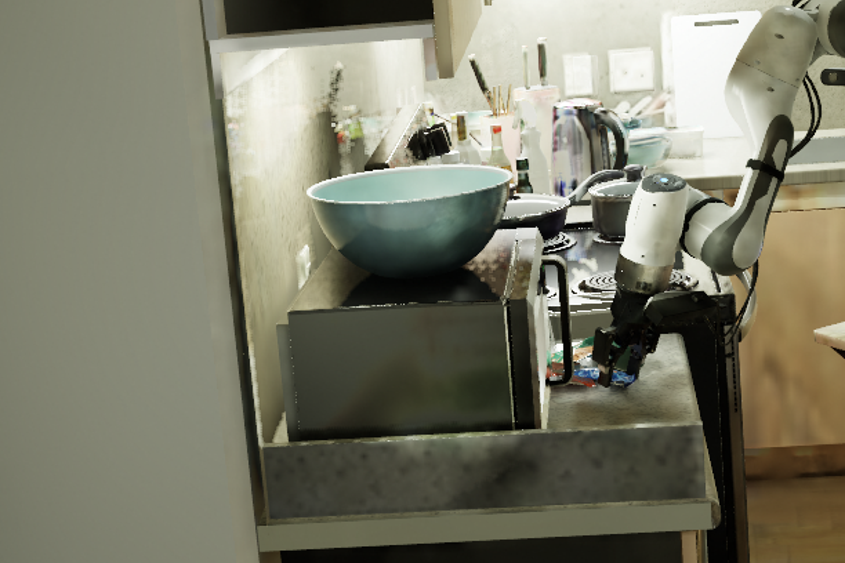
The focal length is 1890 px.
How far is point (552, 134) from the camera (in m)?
4.599
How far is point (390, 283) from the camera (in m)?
2.657
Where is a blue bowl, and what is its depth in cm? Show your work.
Location: (421, 240)
Edge pixels: (323, 229), (503, 214)
Size in pixels = √((503 - 323)² + (229 - 214)²) = 181 px
True size ≈ 25.4 cm
Depth = focal length · true size / size in pixels = 1890 · 25.4 / 181 = 265.2 cm
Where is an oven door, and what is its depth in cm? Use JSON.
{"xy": [739, 542], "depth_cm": 345.6}
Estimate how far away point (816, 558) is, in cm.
457.9
